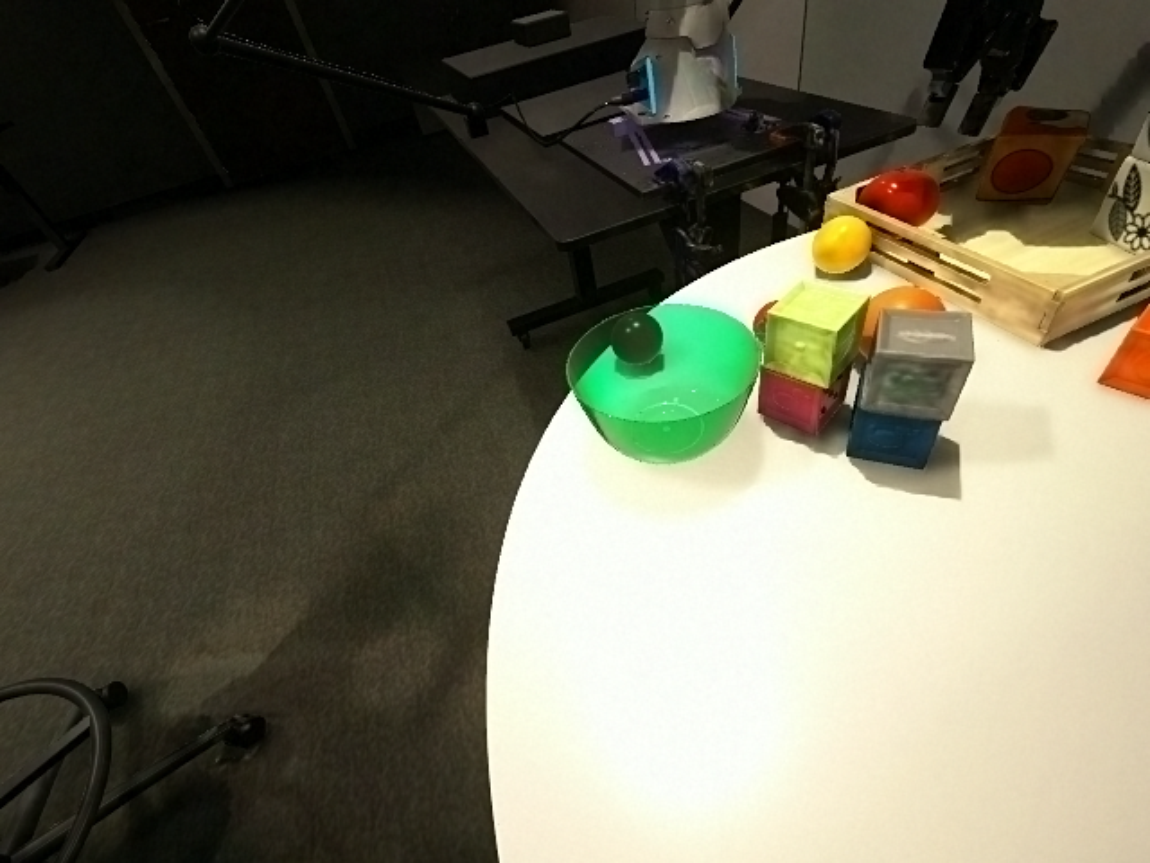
the green bowl at pixel (626, 391) width (real): 149 millimetres.
camera proximity the green bowl at pixel (626, 391) vs the pink cube at pixel (820, 405): The pink cube.
the gray cube at pixel (915, 356) or the swivel chair at pixel (90, 702) nearer camera: The gray cube.
larger camera distance the light green cube at pixel (807, 333) or the yellow fruit at pixel (854, 238): The yellow fruit.
